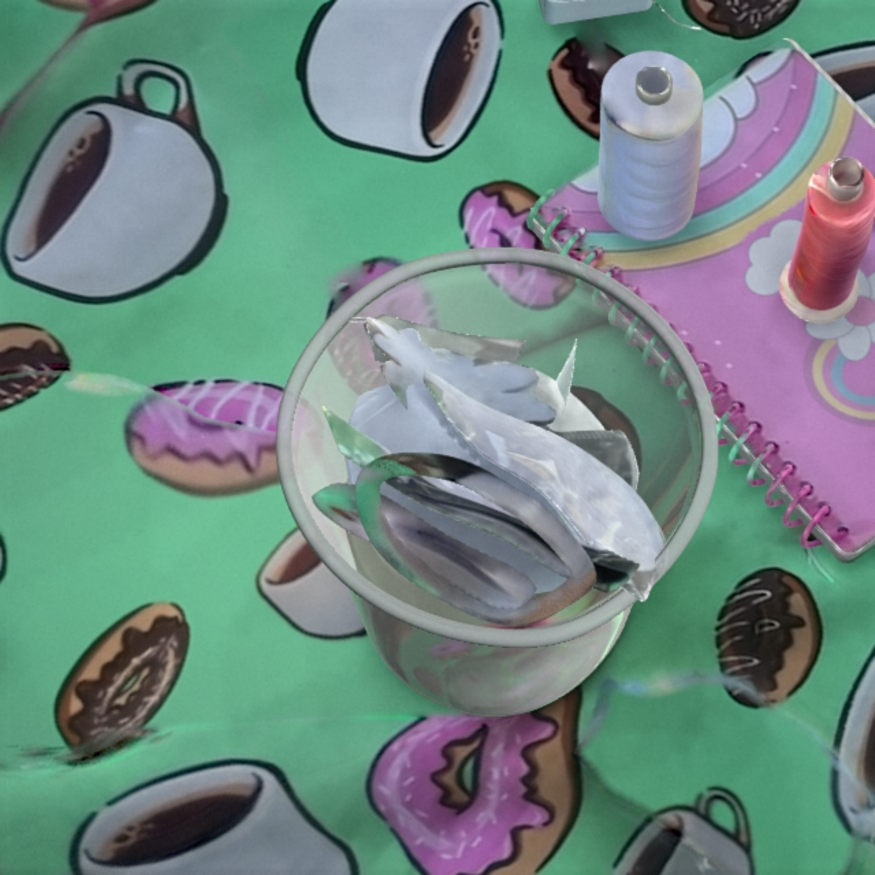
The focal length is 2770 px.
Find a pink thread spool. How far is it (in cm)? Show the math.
Position in the image: (826, 298)
Opposite edges: (799, 230), (866, 250)
Size in the image = √((866 − 799)² + (250 − 230)²) = 70 px
True size ≈ 2.0 cm
Distance = focal length × true size ÷ size in the image = 2770 × 2.0 ÷ 70 = 79.1 cm
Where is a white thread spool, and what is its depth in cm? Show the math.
Position in the image: (635, 136)
Opposite edges: (600, 143), (701, 147)
Size in the image = √((701 − 600)² + (147 − 143)²) = 101 px
True size ≈ 2.9 cm
Distance = focal length × true size ÷ size in the image = 2770 × 2.9 ÷ 101 = 79.5 cm
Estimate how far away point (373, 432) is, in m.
0.708
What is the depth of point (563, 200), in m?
0.844
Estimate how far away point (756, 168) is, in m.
0.849
